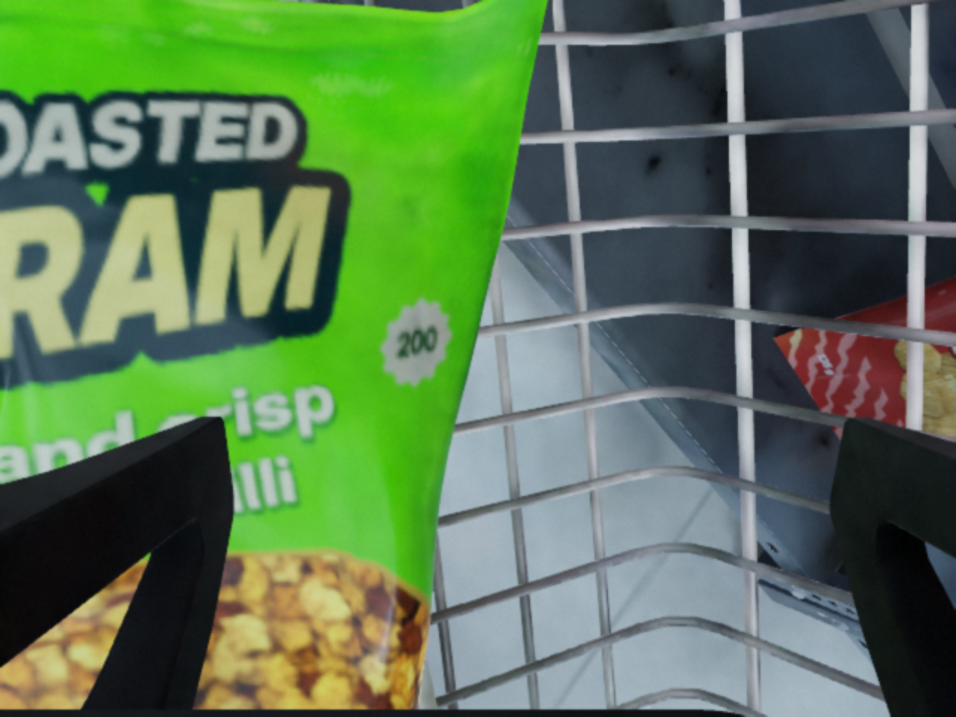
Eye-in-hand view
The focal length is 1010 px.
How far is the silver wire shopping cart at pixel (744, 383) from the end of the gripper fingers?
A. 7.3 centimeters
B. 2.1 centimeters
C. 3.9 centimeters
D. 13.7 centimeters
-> D
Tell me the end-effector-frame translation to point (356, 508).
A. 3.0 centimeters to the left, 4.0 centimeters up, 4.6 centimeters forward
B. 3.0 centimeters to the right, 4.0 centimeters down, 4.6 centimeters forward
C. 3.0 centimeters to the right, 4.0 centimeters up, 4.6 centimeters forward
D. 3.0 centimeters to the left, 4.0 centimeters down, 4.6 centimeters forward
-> D
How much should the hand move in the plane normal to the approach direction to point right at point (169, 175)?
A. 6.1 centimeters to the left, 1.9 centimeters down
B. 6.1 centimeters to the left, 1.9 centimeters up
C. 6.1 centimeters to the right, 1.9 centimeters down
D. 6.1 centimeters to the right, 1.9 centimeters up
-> B
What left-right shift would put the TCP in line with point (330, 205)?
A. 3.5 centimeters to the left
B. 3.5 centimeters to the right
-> A
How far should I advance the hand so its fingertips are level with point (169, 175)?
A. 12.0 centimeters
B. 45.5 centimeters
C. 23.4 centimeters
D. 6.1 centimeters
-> D
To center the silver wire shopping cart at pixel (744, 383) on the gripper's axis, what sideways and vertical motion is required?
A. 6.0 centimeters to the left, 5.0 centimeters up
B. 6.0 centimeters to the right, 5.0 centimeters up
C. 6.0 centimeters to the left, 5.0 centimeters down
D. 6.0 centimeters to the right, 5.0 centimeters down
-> D
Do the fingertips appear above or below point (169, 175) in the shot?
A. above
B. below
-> B
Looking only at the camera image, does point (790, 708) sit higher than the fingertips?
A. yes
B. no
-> B
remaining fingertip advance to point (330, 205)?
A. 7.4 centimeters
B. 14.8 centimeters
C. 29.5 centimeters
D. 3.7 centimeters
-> A
